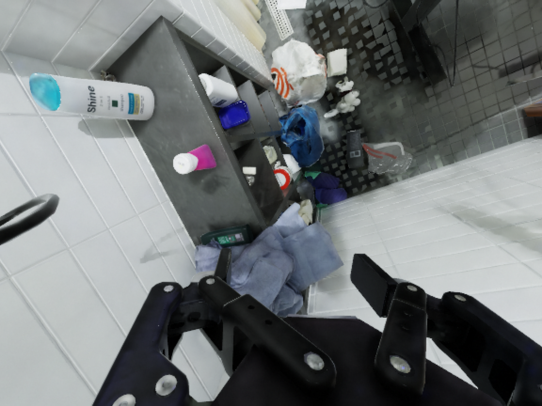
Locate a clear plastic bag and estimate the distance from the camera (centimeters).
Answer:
[386,152], 115.8 centimeters

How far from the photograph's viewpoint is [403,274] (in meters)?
0.63

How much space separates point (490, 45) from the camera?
3.402ft

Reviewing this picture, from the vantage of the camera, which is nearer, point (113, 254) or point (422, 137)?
point (113, 254)

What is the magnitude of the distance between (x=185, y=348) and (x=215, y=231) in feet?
0.87

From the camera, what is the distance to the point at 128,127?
50.8 cm

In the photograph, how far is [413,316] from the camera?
89 mm

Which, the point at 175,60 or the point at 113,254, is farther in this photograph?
the point at 175,60

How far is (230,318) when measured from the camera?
8.2 centimetres

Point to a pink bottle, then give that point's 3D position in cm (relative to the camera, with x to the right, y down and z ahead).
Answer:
(191, 159), at (-15.7, -8.4, 40.4)

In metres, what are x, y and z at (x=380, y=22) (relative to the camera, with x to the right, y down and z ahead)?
(0.495, -0.845, 1.077)

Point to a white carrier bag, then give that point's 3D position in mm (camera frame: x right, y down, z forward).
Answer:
(294, 64), at (92, -633, 1009)

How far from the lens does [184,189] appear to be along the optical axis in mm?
536

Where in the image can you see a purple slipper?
(339, 192)

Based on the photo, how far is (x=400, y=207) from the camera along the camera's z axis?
99.7 cm

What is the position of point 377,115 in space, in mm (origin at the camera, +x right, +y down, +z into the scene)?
(538, -458, 1201)

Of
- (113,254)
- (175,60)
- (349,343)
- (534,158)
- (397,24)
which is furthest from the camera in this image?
(397,24)

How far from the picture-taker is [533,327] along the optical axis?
0.41m

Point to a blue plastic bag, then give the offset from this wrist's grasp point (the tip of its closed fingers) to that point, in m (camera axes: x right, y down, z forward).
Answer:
[302,146], offset (0.137, -0.334, 0.986)

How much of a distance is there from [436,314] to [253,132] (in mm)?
712

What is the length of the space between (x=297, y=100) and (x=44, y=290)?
3.841 ft

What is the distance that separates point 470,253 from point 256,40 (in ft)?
3.86

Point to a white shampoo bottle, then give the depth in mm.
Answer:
(75,100), 322 mm
